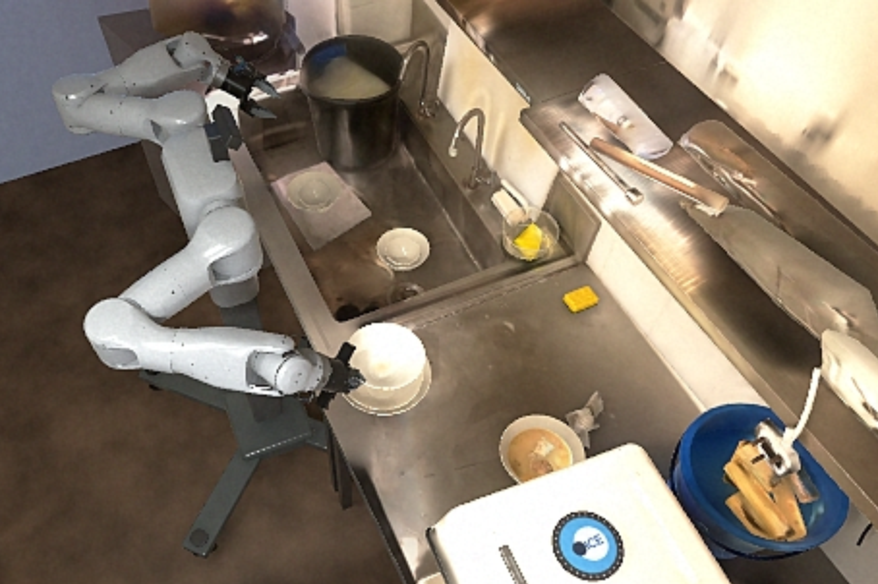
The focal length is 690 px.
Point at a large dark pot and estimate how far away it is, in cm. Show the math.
Position in the image: (351, 68)
Edge pixels: (351, 34), (351, 169)
Span in pixels = 169 − 34 = 135 px
Real span ≈ 40.2 cm
Depth = focal length × real span ÷ span in pixels = 690 × 40.2 ÷ 135 = 205.5 cm
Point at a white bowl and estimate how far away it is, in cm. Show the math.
Position in the image: (374, 356)
Edge pixels: (386, 323), (386, 390)
Span in pixels = 390 − 323 = 67 px
Real span ≈ 15.4 cm
Depth = focal length × real span ÷ span in pixels = 690 × 15.4 ÷ 67 = 158.6 cm
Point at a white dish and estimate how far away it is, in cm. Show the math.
Position in the image: (424, 242)
Edge pixels: (377, 249), (429, 249)
Span in pixels = 429 − 377 = 52 px
Real span ≈ 14.8 cm
Depth = focal length × real span ÷ span in pixels = 690 × 14.8 ÷ 52 = 196.4 cm
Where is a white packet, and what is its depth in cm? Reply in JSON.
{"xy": [614, 103], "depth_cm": 117.3}
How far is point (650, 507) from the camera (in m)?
0.990
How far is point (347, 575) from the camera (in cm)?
224.3
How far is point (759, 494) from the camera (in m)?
1.217
